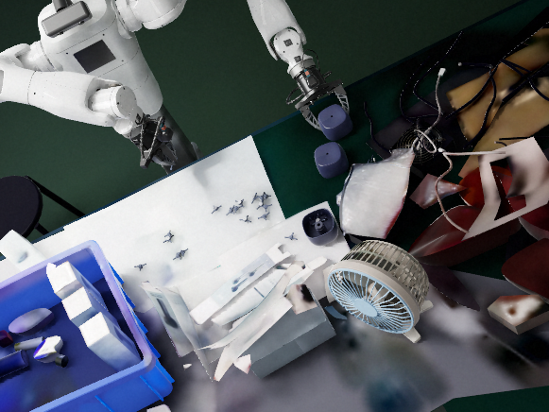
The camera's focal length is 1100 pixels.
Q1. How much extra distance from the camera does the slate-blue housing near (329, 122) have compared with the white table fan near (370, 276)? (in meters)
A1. The slate-blue housing near (329, 122) is 0.52 m farther back.

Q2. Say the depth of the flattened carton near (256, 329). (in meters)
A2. It's 2.72 m away.

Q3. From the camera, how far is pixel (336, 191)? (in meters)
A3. I'd estimate 3.03 m.

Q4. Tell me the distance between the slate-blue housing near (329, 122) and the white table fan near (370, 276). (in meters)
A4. 0.66 m or so.

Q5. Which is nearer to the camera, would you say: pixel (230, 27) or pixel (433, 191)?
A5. The closer one is pixel (433, 191).

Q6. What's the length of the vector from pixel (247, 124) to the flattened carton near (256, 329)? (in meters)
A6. It's about 1.66 m.

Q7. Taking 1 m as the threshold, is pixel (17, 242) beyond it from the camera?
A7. Yes

